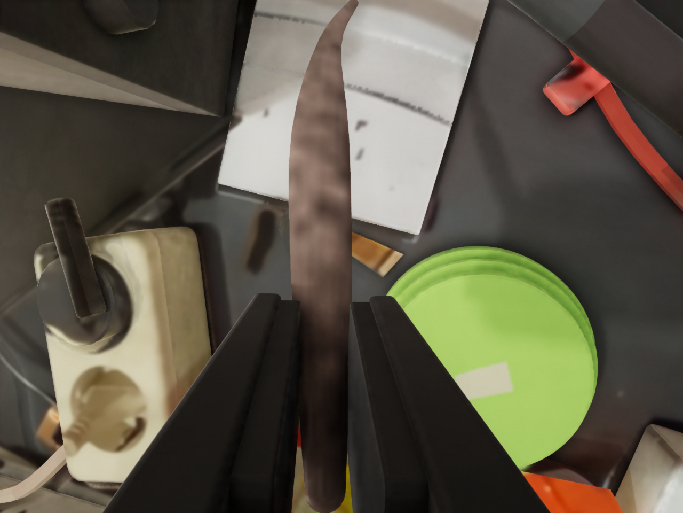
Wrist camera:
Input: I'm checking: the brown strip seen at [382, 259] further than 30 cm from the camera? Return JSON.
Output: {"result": false}
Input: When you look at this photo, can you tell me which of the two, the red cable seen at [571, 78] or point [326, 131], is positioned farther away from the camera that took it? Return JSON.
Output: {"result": "red cable seen at [571, 78]"}
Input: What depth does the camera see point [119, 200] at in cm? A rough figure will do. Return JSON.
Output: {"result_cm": 21}
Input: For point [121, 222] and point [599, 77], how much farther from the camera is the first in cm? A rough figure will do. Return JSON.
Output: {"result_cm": 6}
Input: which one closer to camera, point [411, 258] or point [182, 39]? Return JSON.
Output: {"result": "point [182, 39]"}
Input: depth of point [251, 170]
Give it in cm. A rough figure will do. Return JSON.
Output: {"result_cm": 19}
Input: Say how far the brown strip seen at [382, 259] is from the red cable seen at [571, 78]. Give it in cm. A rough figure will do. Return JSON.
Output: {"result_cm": 9}
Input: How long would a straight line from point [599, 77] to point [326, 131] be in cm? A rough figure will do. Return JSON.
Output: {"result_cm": 12}
